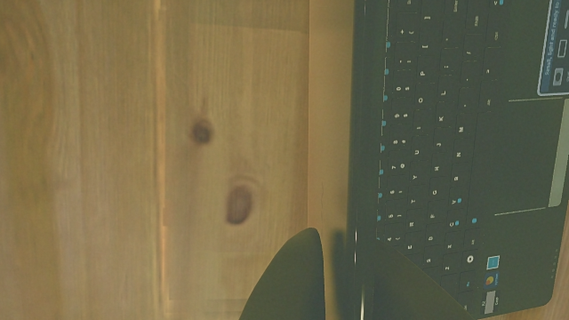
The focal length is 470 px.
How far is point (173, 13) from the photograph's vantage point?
0.994 ft

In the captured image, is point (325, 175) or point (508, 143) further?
point (508, 143)

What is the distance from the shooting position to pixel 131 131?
0.318m

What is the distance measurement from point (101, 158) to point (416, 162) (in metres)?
0.212

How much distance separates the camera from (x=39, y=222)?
325mm

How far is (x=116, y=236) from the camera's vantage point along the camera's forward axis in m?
0.335

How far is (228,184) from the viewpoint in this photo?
33.8 cm

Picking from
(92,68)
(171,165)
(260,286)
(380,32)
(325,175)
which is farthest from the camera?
(171,165)

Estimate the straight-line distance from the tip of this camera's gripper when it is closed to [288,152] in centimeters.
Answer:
17.2

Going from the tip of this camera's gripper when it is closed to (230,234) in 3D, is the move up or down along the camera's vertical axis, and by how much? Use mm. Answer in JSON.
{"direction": "down", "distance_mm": 22}

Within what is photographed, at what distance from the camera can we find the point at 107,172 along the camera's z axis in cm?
32.3

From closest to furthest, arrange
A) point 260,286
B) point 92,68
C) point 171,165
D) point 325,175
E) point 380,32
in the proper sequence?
point 380,32
point 260,286
point 325,175
point 92,68
point 171,165

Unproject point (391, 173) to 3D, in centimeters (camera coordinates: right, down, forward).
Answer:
(7.1, 0.9, 31.6)

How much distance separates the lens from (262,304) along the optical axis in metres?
0.114

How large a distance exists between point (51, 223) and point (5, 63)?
4.29 inches

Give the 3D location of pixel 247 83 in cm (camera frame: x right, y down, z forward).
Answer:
(-2.5, -5.2, 32.1)

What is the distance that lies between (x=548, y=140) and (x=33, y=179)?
364mm

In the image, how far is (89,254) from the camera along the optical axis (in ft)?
1.102

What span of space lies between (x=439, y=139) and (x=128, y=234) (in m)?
0.225

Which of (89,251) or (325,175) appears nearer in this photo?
(325,175)

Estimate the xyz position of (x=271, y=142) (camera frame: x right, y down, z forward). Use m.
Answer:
(-0.009, -0.012, 0.335)

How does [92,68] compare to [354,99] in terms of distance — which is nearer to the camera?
[354,99]

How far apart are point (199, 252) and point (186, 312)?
51 mm

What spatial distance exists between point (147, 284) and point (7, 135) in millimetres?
139

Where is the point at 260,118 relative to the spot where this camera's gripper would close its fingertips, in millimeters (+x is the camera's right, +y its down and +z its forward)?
(-34, -61, 158)

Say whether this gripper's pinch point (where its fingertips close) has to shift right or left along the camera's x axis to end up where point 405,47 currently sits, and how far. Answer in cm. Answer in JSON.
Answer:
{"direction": "right", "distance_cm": 5.7}

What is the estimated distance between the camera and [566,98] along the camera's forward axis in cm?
34.3
